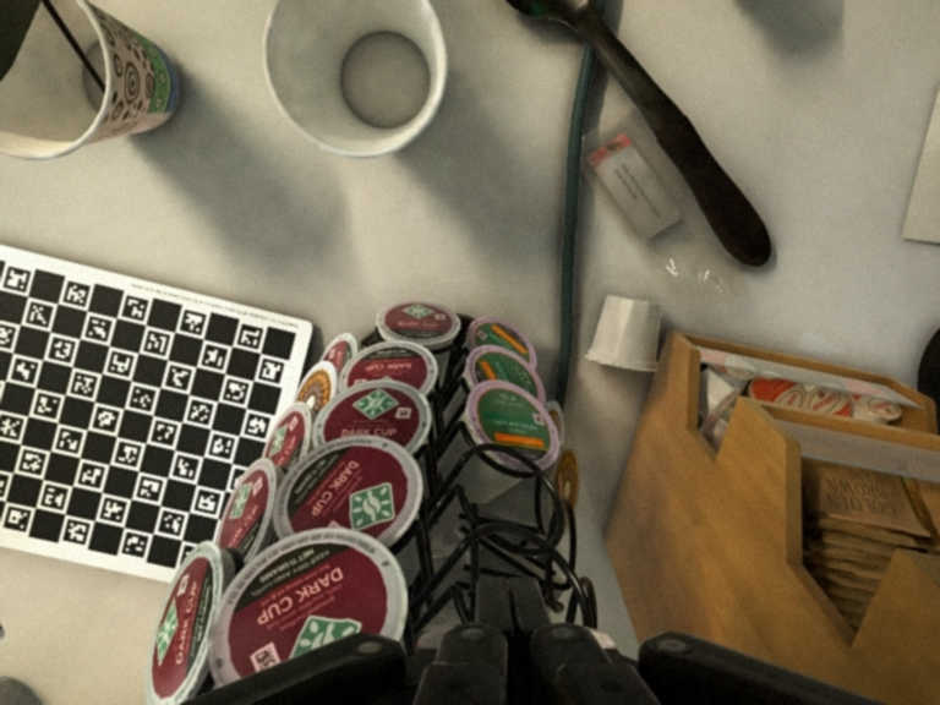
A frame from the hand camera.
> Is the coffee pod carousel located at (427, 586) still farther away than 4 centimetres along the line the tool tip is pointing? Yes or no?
yes
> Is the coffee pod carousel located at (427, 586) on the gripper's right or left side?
left
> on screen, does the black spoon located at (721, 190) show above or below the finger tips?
above
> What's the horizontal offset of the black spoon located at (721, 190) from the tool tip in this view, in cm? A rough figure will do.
15 centimetres right
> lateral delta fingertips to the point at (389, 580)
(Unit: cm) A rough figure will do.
3 centimetres left
